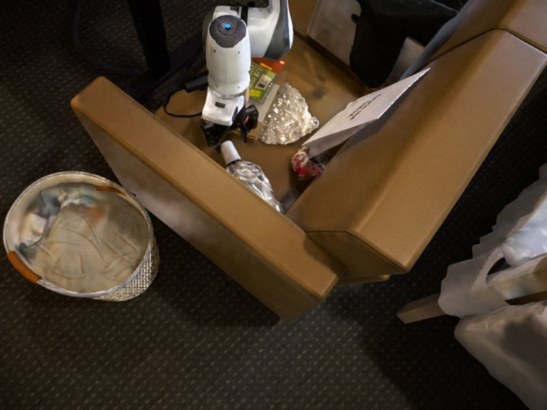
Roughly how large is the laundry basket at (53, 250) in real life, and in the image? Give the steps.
Physical size ≈ 42.7 cm
Edges: (3, 225), (156, 243)
Apparent size = sqrt((156 - 3)^2 + (243 - 225)^2) = 154 px
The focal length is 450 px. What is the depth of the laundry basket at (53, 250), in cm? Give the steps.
Depth = focal length * physical size / apparent size = 450 * 42.7 / 154 = 124.8 cm
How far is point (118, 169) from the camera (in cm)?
121.9
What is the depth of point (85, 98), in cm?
97.2
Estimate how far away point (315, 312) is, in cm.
154.2
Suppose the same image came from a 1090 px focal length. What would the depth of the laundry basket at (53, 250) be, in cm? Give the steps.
Depth = focal length * physical size / apparent size = 1090 * 42.7 / 154 = 302.2 cm
